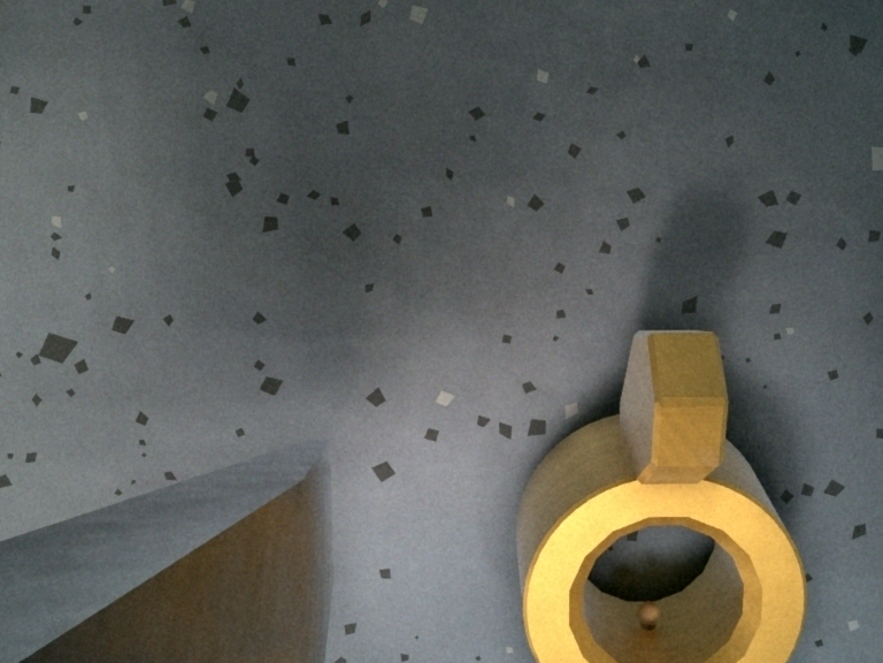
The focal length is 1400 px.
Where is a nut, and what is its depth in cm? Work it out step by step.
Position in the image: (739, 585)
Endpoints: (521, 496), (767, 496)
Apparent size = 767 − 521 = 246 px
Actual size ≈ 2.1 cm
Distance = focal length × actual size ÷ apparent size = 1400 × 2.1 ÷ 246 = 12.0 cm
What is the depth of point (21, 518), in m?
0.123
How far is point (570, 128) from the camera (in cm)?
11.5
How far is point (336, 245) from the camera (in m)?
0.117
